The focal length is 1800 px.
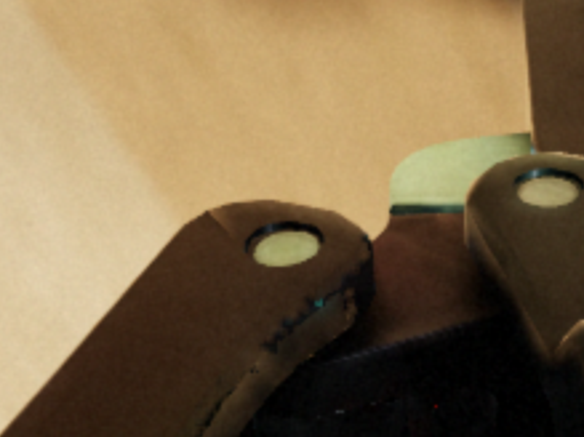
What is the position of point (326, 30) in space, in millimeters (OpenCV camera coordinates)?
(4, -20, 194)

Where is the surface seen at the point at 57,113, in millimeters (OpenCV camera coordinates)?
(-26, -12, 203)

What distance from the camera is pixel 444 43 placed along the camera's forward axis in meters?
0.19

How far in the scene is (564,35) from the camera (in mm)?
152

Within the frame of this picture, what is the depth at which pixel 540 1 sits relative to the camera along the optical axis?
0.16 meters

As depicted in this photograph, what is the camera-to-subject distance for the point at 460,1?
19.0 centimetres

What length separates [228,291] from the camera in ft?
0.38

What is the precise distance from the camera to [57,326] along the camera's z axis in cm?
21.8

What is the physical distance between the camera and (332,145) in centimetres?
20.1

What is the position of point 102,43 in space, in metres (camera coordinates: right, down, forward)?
(-0.020, -0.019, 0.198)

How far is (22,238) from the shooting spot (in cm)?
21.2

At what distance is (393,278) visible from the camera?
12.6 centimetres
